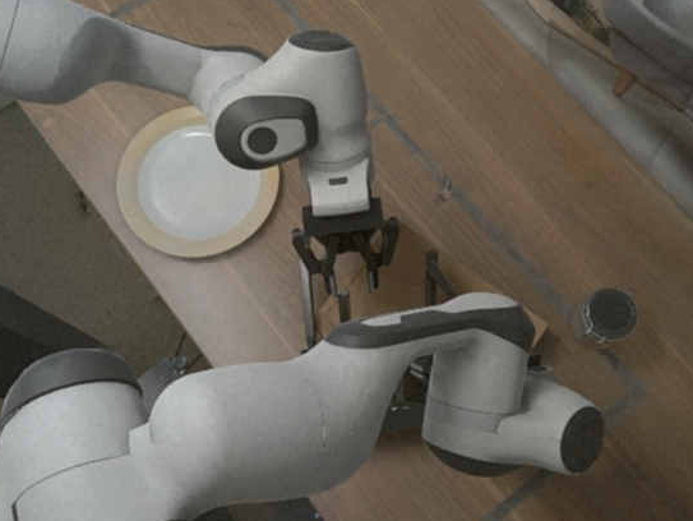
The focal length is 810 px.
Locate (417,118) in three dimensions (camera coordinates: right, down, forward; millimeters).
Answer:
(119, -236, 1344)

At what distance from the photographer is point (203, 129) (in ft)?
4.41

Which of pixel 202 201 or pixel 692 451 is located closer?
pixel 692 451

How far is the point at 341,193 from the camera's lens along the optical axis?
892 millimetres

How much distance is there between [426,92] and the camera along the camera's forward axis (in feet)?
4.45

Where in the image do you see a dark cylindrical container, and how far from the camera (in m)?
[614,316], 1.154 m

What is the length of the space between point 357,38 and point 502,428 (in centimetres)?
81.3

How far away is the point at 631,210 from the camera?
1289 millimetres

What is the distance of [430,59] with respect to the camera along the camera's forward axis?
1373 mm

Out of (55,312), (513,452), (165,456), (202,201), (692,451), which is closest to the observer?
(165,456)

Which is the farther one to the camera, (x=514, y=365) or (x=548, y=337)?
(x=548, y=337)

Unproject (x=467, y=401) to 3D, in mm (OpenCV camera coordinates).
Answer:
(119, 139, 799)

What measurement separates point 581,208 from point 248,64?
63.4 cm

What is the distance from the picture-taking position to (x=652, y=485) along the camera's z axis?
117.3 centimetres

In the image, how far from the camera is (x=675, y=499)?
116.7cm

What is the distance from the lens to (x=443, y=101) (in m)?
1.35

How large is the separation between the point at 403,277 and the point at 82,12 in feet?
2.00

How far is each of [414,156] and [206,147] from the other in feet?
1.13
